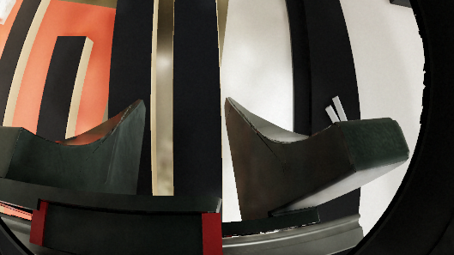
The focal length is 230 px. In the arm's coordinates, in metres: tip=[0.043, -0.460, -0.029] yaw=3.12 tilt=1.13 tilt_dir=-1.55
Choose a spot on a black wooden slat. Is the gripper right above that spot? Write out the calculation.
Black wooden slat: at (200, 3)
Spot straight below the gripper: (189, 105)
Gap right in the image ~ 0.012 m
Gap up in the image ~ 0.094 m
Image right, in the arm's axes = (cos(yaw), sin(yaw)) = (cos(3.12), sin(3.12)) = (-1.000, 0.022)
Image up, in the arm's axes = (-sin(yaw), cos(yaw)) = (-0.022, -1.000)
Move = gap right * image right + gap up * image up = 0.012 * (-1.000, 0.022) + 0.094 * (-0.022, -1.000) = (-0.014, -0.094) m
Goal = tip + move = (0.043, -0.460) + (-0.014, -0.094) = (0.029, -0.554) m
Length of the move = sqrt((-0.014)**2 + (-0.094)**2) = 0.095 m
Lined up (within 0.02 m)? 0.095 >= 0.02, so no
